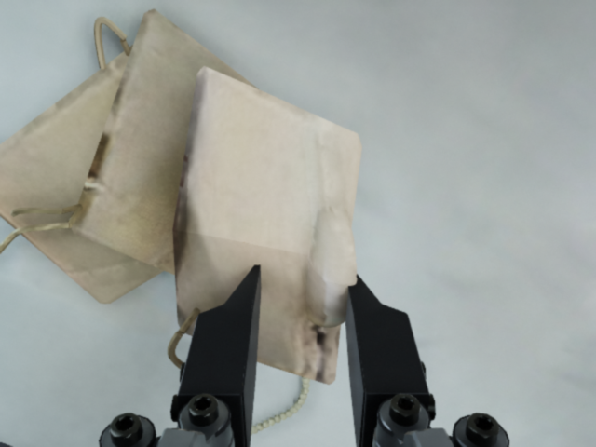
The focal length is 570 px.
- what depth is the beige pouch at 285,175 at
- about 15.9 centimetres
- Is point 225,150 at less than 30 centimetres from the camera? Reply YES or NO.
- YES
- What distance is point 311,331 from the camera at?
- about 17.0 centimetres
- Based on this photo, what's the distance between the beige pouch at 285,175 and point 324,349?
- about 5.4 centimetres
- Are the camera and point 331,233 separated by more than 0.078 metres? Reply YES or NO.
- YES
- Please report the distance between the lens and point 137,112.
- about 20.5 centimetres
